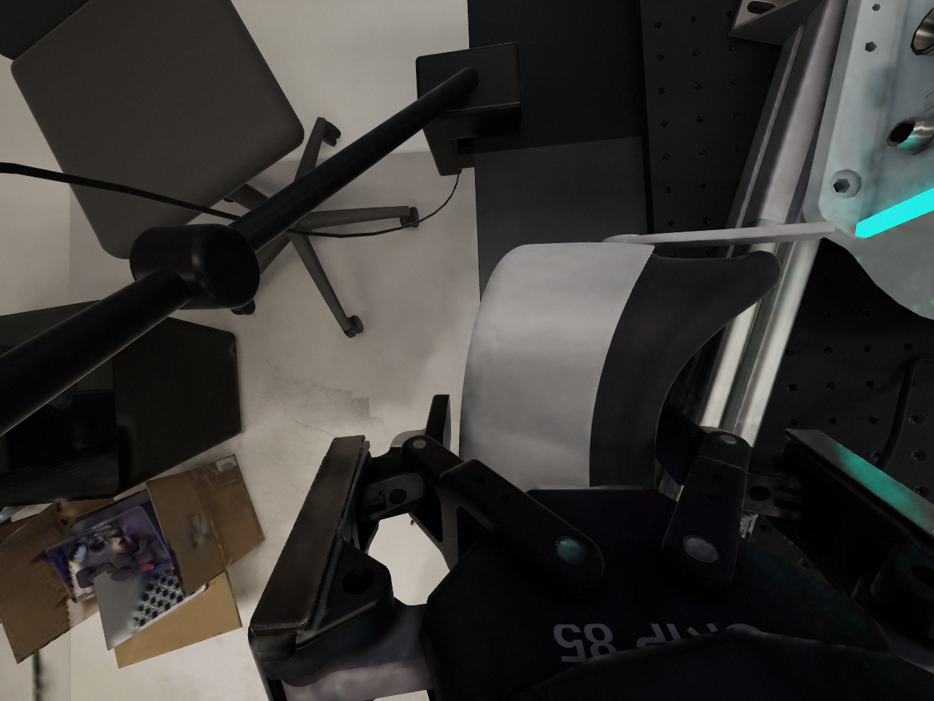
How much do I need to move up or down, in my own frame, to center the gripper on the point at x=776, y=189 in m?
up: 0.103

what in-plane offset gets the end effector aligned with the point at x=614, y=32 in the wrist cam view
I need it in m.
right: 0.082; up: 0.230

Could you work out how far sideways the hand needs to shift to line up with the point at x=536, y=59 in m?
right: 0.021

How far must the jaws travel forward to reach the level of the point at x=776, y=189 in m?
0.087

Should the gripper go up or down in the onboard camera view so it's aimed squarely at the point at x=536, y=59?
up

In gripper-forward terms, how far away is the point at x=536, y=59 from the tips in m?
0.196

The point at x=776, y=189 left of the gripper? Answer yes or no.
No

